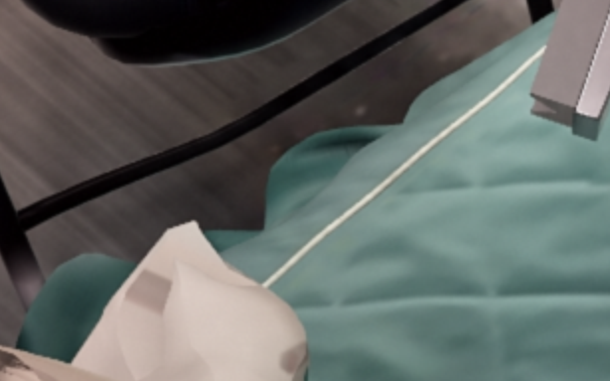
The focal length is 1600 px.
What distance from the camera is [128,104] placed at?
135.6 centimetres

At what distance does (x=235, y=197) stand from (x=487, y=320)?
2.677 ft

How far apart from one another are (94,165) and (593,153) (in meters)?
0.827

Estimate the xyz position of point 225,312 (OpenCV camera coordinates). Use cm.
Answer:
(-1.3, 2.0, 25.7)

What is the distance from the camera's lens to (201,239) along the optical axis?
27.5 cm

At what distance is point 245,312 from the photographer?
259 millimetres

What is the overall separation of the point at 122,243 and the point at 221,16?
0.411 meters

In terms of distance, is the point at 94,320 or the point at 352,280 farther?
the point at 94,320

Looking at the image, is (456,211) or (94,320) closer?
(456,211)

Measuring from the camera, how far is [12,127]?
1.337 meters

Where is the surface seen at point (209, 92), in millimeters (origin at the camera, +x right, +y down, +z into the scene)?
(-81, -84, 1366)

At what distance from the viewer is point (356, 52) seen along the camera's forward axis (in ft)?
3.989

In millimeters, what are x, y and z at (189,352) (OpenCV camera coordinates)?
(-18, 25, 252)

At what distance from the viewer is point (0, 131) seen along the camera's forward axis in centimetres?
133.4

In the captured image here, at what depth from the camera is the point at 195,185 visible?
4.294ft

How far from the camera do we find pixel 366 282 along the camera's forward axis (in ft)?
1.677

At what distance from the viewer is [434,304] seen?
0.501 m

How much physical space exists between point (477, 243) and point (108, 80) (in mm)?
892

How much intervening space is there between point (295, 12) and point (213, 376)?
68.7 centimetres

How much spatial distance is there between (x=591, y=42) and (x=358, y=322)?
262 millimetres
